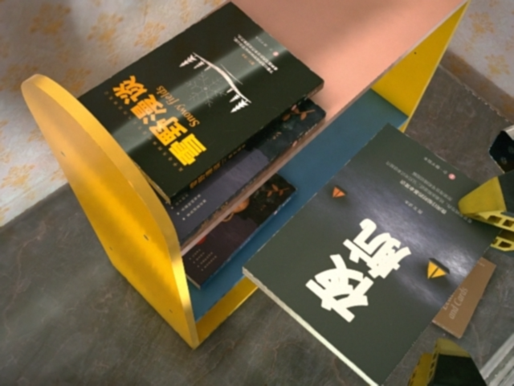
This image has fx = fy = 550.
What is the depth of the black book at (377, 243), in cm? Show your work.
Physical size ≈ 14.4 cm
Edges: (318, 191), (445, 302)
Size in pixels = √((445 − 318)² + (302 − 191)²) = 169 px
Depth = focal length × physical size ÷ size in pixels = 550 × 14.4 ÷ 169 = 46.9 cm
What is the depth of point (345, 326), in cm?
44.1
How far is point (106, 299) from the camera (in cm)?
89.9
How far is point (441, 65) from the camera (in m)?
1.23
